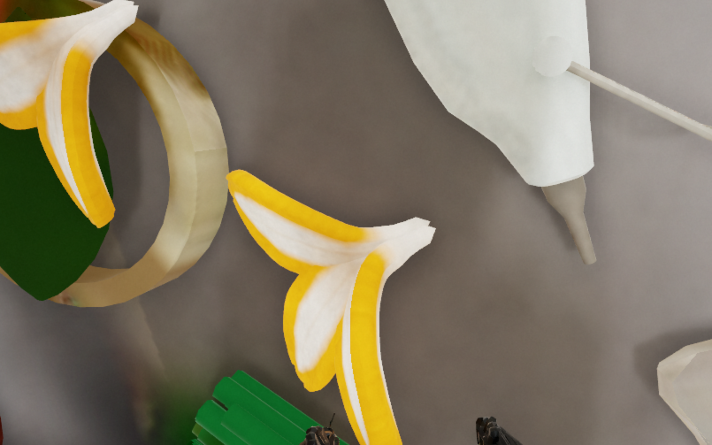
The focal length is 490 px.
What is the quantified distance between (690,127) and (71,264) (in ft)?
0.467

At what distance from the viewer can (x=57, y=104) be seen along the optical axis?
0.349 feet

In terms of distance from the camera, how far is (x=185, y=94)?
116 mm

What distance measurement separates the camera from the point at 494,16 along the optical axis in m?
0.075

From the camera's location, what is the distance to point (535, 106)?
78mm

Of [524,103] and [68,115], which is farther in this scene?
[68,115]

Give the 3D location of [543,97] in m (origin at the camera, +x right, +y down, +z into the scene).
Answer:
(0.030, -0.020, 0.077)

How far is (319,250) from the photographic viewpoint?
0.349 feet

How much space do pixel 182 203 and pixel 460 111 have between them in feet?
0.229

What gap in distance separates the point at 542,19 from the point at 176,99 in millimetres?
80

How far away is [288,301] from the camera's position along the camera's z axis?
0.389 feet

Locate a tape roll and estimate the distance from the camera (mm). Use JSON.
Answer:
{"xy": [206, 154], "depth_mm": 118}

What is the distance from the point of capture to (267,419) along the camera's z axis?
0.125 meters

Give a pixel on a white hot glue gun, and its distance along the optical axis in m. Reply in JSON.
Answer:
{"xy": [533, 104], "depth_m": 0.078}

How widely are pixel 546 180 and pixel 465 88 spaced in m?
0.021

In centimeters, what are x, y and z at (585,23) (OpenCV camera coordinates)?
(3.7, -3.2, 7.7)

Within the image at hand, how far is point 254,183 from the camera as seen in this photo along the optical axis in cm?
10.7

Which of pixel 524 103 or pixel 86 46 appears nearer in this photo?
pixel 524 103
